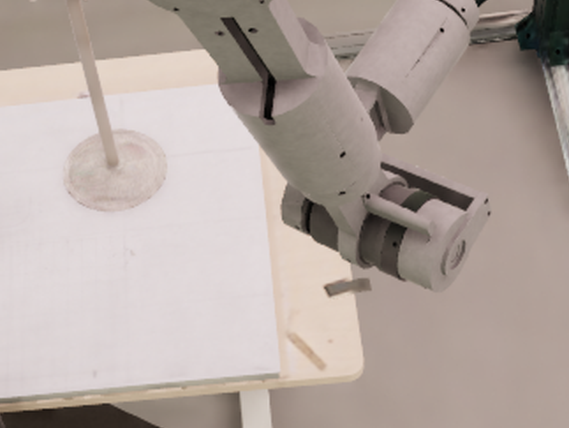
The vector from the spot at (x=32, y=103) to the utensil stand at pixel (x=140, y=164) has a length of twenty-four centimetres.
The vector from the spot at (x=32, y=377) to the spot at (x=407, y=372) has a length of eighty-nine centimetres.
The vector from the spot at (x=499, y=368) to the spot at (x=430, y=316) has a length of sixteen centimetres.
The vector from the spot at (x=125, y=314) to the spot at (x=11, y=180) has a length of twenty-nine centimetres.
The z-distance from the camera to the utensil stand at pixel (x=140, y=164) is one hundred ninety-five centimetres.
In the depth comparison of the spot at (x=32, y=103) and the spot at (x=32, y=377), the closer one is the spot at (x=32, y=377).
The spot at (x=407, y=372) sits two hundred forty-eight centimetres from the camera.
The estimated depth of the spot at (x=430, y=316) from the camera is two hundred fifty-five centimetres.
